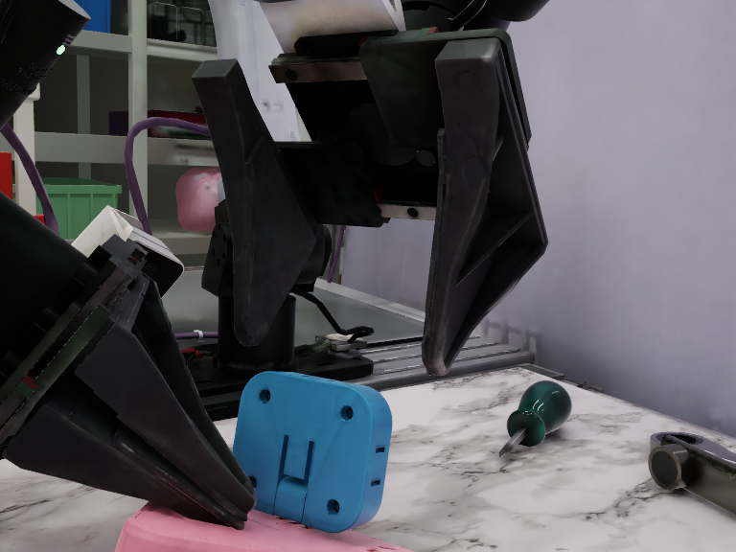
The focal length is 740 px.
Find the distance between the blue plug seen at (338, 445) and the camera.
Close to 288 millimeters.
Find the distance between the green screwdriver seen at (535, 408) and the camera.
Close to 500 millimeters.
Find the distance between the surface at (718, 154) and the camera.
Close to 593 millimeters.
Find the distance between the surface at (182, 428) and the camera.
Close to 250 millimeters.
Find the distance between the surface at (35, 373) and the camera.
Close to 244 millimeters.
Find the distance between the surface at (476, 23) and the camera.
Close to 350 millimeters.
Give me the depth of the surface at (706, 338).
Close to 603 millimeters.
